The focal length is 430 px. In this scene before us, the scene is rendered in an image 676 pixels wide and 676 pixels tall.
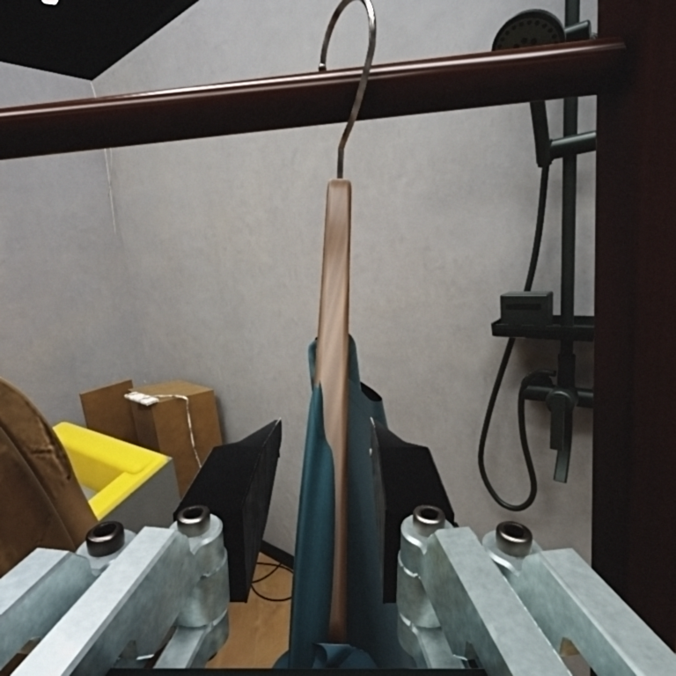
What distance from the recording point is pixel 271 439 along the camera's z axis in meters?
0.117

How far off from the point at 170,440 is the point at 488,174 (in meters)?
1.540

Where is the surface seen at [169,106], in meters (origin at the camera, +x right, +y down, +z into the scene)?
(-0.086, -0.118, 0.220)

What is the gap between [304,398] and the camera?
1574 mm

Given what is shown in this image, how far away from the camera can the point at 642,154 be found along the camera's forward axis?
208mm

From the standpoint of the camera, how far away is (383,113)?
0.737 feet

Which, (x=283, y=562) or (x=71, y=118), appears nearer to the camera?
(x=71, y=118)

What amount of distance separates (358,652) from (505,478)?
118.6 cm

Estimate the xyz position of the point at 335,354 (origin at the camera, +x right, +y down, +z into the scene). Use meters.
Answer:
(-0.001, 0.006, 0.159)

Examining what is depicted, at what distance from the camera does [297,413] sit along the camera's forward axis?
1617 mm

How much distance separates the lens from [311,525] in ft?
0.364

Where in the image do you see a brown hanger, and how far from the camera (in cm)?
(336,312), 17.3 cm

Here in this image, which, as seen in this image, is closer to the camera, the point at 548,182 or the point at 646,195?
the point at 646,195

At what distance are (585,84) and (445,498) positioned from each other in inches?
9.12

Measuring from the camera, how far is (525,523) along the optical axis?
114.5 cm

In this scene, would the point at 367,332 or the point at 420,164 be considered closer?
the point at 420,164

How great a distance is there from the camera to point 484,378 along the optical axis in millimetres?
1127

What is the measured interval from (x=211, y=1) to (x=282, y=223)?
76.7cm
